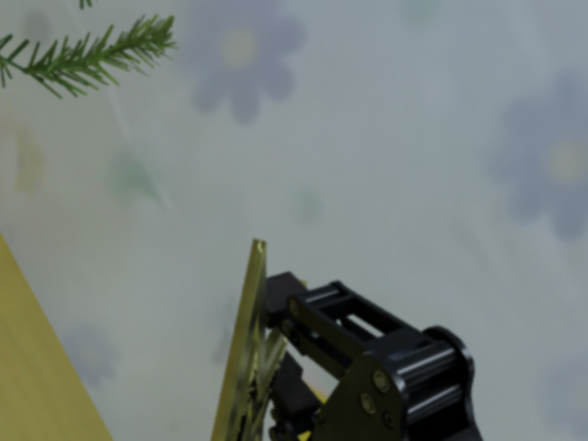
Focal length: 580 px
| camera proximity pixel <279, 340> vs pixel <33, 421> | pixel <279, 340> |
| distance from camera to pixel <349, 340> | 151 mm |
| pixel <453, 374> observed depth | 148 mm |
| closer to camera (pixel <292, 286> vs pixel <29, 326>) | pixel <292, 286> |
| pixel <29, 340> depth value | 476 mm |
